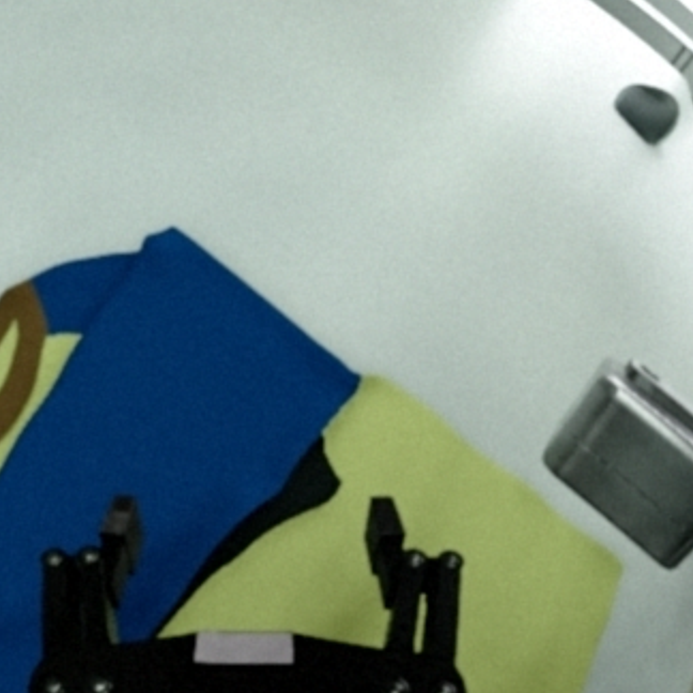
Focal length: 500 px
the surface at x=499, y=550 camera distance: 0.28 metres
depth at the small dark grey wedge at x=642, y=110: 0.68 metres
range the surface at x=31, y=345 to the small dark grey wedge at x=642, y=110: 0.90 metres
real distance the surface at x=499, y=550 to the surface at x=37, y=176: 0.39 metres
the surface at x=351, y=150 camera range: 0.40 metres
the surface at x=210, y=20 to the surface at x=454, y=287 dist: 0.39 metres
